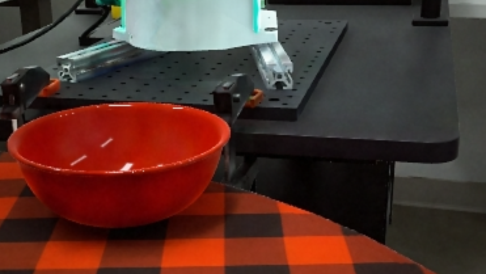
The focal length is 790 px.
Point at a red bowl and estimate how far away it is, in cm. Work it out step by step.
Pixel: (98, 185)
Edges: (18, 165), (217, 165)
Span in the image = 217 - 18 = 199 px
Real span ≈ 13.7 cm
Depth = focal length × real span / span in the image = 790 × 13.7 / 199 = 54.4 cm
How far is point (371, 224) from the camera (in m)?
1.40
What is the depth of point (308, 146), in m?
0.68
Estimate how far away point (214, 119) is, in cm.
60.2
